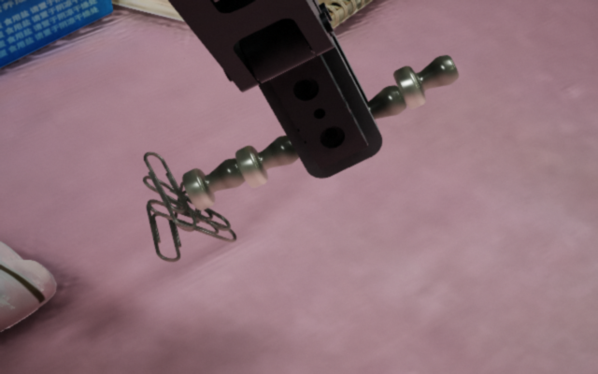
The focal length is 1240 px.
is the camera less than 200 millimeters away from the small metal paper clip at <166, 203>

no

Tell me which of the dark segmented rod at <225, 174> and the spot at pixel <48, 280> sits nearer to the lens.

Looking at the dark segmented rod at <225, 174> and the spot at pixel <48, 280>, what sits nearer the lens is the dark segmented rod at <225, 174>.

Measure the straight-line distance from the small metal paper clip at <166, 203> to the dark segmented rod at <225, 174>. Measure in millimetres.

The vector from the small metal paper clip at <166, 203> to the dark segmented rod at <225, 174> has a length of 18 millimeters.

So how far away from us is the spot at pixel <85, 12> in this picture (millimetres)?

From the lens, the spot at pixel <85, 12> is about 614 millimeters away.

Which is farther out, the spot at pixel <175, 19> or the spot at pixel <319, 123>?

Checking the spot at pixel <175, 19> against the spot at pixel <319, 123>, the farther from the camera turns out to be the spot at pixel <175, 19>.

distance camera the spot at pixel <349, 75>
Measure in millimetres.

Measured from the camera, the spot at pixel <349, 75> is 319 millimeters away.

